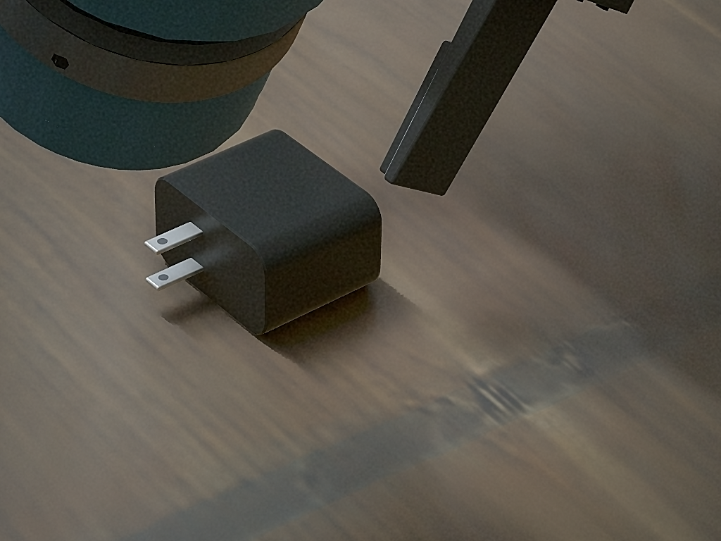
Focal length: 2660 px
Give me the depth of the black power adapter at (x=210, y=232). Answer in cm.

74.9

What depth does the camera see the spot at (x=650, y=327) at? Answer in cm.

75.9

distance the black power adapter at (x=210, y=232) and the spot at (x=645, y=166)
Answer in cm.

15.2

